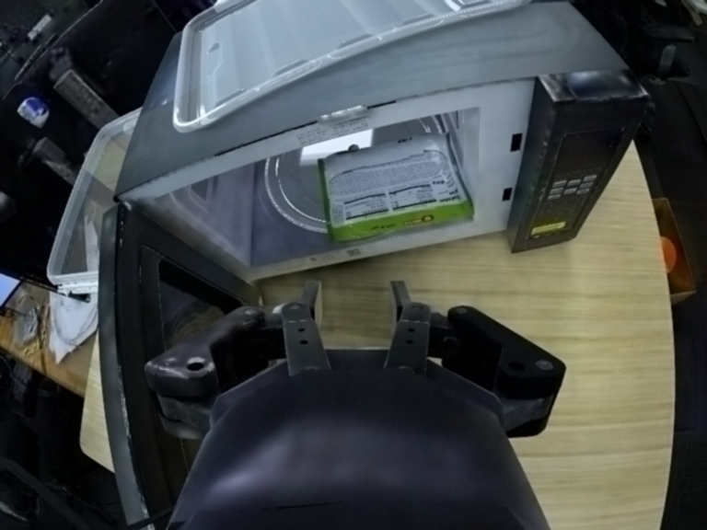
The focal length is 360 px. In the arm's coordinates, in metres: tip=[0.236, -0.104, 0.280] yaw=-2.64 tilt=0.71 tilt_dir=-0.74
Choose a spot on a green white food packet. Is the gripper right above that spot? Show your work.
Green white food packet: at (404, 187)
Where the gripper would land: (407, 351)
Error right in the picture ≈ 0.017 m
Error up in the picture ≈ 0.160 m
Picture right, in the arm's axes = (cos(yaw), sin(yaw)) = (cos(-2.64), sin(-2.64)) = (-0.877, -0.481)
Picture up, in the arm's axes = (-sin(yaw), cos(yaw)) = (0.481, -0.877)
Move = error right · picture right + error up · picture up = 0.017 · (-0.877, -0.481) + 0.160 · (0.481, -0.877) = (0.062, -0.148) m
Target = tip + move = (0.236, -0.104) + (0.062, -0.148) = (0.298, -0.252) m
Distance to move = √(0.062² + (-0.148)²) = 0.160 m
Lined up (within 0.02 m)? 0.160 ≥ 0.02, so no
